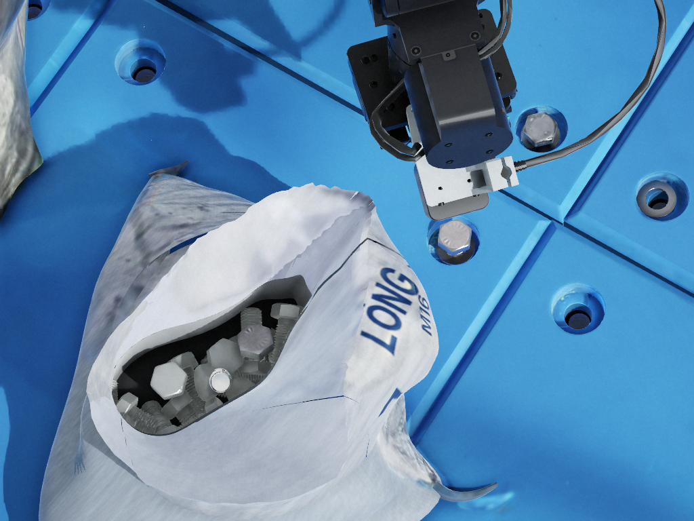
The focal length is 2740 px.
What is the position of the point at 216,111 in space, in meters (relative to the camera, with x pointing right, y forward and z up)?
(-0.101, 2.124, 0.115)

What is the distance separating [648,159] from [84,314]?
0.443 m

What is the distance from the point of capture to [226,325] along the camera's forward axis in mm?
2000

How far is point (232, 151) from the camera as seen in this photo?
211.1cm

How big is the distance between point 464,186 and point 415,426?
27.8 centimetres

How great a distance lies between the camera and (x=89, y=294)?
2.075 metres

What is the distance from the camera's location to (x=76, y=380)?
200.0 centimetres

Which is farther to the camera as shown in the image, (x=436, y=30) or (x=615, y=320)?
(x=615, y=320)

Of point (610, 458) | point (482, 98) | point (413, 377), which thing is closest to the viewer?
point (482, 98)

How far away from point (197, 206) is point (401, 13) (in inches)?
14.98

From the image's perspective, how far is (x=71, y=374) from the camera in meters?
2.053

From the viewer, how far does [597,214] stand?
6.797 ft

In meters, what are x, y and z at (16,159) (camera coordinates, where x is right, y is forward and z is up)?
(-0.253, 2.103, 0.078)

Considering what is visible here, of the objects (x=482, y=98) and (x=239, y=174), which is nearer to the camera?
(x=482, y=98)

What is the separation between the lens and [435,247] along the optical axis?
82.14 inches

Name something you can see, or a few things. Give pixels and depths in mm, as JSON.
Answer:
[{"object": "silver bolt", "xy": [448, 236], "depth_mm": 2060}, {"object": "silver washer", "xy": [663, 185], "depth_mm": 2089}]

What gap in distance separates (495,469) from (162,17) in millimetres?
454

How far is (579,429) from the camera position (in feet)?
6.596
